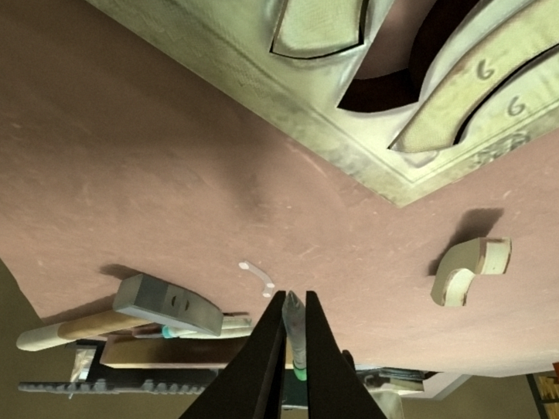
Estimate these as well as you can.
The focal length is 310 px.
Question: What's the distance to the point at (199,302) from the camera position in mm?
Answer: 312

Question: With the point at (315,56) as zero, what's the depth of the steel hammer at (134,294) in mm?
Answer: 173

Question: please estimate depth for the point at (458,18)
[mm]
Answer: 82

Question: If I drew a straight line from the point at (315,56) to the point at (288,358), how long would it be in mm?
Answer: 414

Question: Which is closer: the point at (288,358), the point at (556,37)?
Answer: point at (556,37)

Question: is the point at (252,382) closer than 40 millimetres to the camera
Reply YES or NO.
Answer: NO

